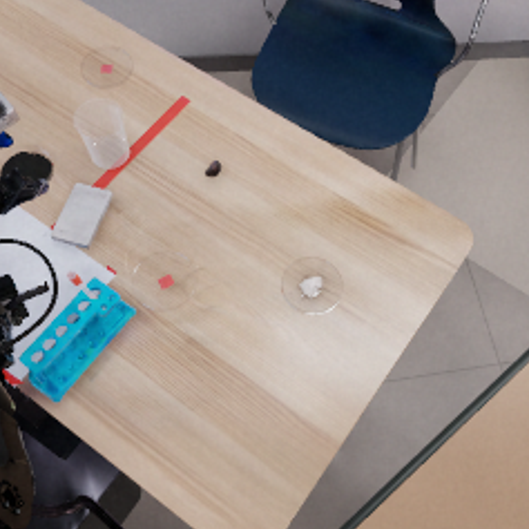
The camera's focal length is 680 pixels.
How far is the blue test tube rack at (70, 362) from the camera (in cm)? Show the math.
Physical span: about 17.0 cm
Edges: (33, 385), (114, 292)
Span in pixels = sqrt((114 - 33)^2 + (385 - 292)^2) = 123 px
Distance = focal length * physical span / span in pixels = 680 * 17.0 / 123 = 94.0 cm
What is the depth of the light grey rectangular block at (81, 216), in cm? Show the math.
Physical span: about 10.2 cm
Edges: (68, 243), (96, 187)
Span in pixels = sqrt((96 - 68)^2 + (243 - 187)^2) = 63 px
Distance = focal length * physical span / span in pixels = 680 * 10.2 / 63 = 110.1 cm
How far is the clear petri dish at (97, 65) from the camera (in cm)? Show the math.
Physical span: about 9.4 cm
Edges: (80, 66), (133, 66)
Span in pixels = 133 - 80 = 53 px
Distance = focal length * physical span / span in pixels = 680 * 9.4 / 53 = 120.6 cm
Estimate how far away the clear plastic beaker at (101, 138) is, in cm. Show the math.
Physical span: about 11.2 cm
Edges: (95, 98), (107, 169)
Span in pixels = sqrt((107 - 95)^2 + (169 - 98)^2) = 72 px
Distance = focal length * physical span / span in pixels = 680 * 11.2 / 72 = 105.8 cm
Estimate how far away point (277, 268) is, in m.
1.03
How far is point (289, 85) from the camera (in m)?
1.56
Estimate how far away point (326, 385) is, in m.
0.95
